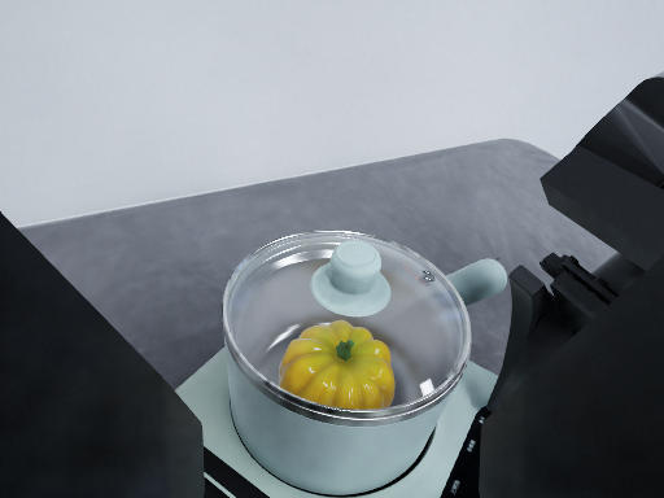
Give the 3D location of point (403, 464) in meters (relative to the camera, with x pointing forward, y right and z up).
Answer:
(0.285, 0.046, -0.138)

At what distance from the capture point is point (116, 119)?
1.708 ft

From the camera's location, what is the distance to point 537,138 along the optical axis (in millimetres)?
1011

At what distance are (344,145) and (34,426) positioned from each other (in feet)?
2.359

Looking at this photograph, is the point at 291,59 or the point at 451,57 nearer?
the point at 291,59

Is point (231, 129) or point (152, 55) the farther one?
point (231, 129)

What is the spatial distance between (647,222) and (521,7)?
710 mm

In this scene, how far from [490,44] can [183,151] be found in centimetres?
54.7

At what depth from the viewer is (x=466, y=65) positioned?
0.763m

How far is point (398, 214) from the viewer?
650mm

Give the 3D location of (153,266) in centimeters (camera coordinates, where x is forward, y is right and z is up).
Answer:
(50.5, -20.1, -2.0)

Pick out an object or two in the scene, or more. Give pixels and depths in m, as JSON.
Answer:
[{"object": "small green pot", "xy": [258, 415], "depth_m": 0.256}, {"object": "lid", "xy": [322, 339], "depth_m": 0.246}]

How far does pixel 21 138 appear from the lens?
48.1 cm

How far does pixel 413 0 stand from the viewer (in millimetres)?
635

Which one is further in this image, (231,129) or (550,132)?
(550,132)

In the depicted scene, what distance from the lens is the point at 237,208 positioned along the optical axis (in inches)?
24.22

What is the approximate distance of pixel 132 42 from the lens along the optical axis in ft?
1.587
